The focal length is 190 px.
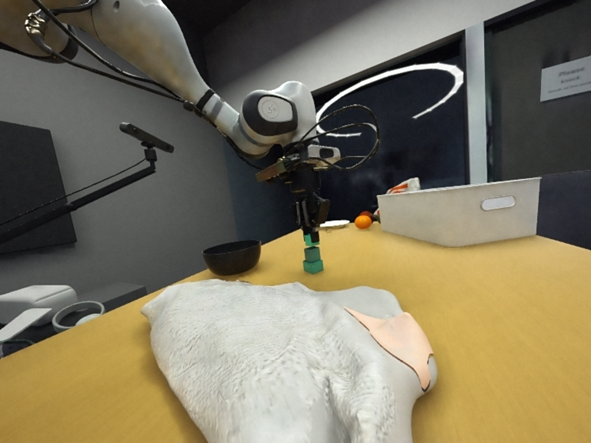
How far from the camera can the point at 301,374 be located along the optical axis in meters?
0.15

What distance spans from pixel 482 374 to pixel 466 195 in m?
0.47

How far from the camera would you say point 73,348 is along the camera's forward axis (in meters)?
0.28

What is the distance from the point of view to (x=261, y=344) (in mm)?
183

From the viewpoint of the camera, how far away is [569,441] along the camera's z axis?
0.12 meters

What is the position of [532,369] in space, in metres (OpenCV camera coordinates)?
(0.215, 0.134, 0.168)

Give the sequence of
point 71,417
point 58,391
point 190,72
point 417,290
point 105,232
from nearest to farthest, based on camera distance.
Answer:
point 71,417, point 58,391, point 417,290, point 190,72, point 105,232

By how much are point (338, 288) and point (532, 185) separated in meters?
0.62

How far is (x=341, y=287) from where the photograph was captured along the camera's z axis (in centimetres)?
36.8

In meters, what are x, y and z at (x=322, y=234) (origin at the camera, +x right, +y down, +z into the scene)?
(0.139, 0.068, 0.944)

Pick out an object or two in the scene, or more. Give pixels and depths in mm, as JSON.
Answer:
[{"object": "white plastic bin", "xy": [429, 220], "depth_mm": 565}, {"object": "black bowl", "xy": [224, 265], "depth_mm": 485}]

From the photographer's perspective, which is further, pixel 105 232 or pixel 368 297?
pixel 105 232

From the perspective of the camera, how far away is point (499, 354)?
0.19 m

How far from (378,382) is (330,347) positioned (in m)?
0.06

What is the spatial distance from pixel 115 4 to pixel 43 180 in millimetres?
1752

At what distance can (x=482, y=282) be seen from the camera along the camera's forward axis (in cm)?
32.1

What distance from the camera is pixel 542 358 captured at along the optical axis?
0.18 m

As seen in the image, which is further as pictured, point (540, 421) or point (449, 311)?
point (449, 311)
